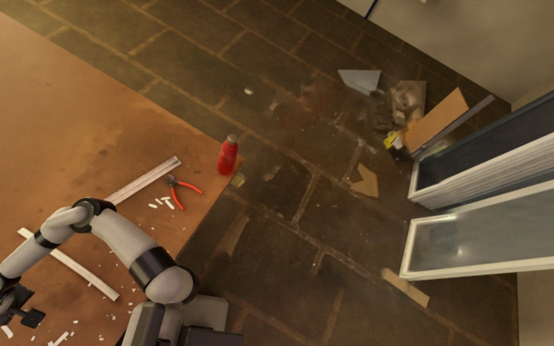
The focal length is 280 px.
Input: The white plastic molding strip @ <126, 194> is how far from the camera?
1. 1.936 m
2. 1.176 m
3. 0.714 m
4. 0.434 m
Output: 2
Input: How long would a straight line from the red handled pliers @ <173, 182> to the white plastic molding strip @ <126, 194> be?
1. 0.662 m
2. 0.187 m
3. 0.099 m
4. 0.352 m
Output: 2
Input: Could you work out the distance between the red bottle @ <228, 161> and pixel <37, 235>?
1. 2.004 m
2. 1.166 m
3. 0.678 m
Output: 3
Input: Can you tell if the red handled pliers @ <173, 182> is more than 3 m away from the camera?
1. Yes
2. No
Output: 2
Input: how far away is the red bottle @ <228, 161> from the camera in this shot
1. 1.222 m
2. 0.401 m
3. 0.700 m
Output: 1
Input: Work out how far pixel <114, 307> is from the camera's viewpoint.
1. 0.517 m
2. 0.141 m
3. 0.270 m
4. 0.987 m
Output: 4
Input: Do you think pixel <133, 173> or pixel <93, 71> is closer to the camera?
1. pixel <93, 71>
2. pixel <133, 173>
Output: 2
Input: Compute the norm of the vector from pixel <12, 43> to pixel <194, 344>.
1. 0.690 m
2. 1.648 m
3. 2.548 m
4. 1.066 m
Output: 2
